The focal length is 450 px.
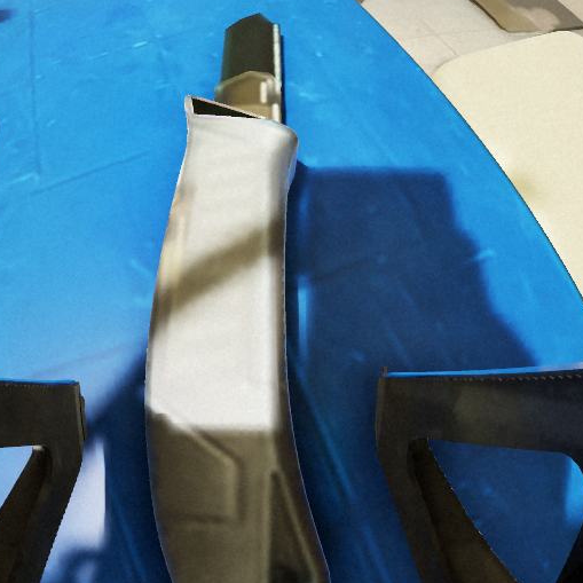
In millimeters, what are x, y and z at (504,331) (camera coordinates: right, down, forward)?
(58, 12, 113)

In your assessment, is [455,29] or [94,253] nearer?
[94,253]

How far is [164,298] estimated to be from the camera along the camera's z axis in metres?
0.090

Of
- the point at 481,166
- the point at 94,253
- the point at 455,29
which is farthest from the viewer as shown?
the point at 455,29

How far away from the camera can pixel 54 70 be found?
0.140 meters

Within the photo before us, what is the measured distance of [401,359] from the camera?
0.355 ft

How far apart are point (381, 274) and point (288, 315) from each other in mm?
27

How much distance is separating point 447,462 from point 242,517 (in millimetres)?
52

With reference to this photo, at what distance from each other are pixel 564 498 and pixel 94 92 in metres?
0.193

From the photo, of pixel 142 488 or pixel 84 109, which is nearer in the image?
pixel 142 488

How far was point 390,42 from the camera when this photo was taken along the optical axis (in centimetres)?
15.4

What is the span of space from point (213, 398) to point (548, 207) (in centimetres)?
28.0

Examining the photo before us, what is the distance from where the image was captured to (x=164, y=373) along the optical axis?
0.084 m

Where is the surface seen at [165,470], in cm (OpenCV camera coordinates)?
(-2.3, 3.4, 7.7)

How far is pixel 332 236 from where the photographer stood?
4.71 inches

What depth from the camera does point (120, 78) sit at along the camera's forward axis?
139 millimetres

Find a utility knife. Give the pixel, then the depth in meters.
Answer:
(214, 554), 0.072 meters

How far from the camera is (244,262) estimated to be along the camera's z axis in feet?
0.310
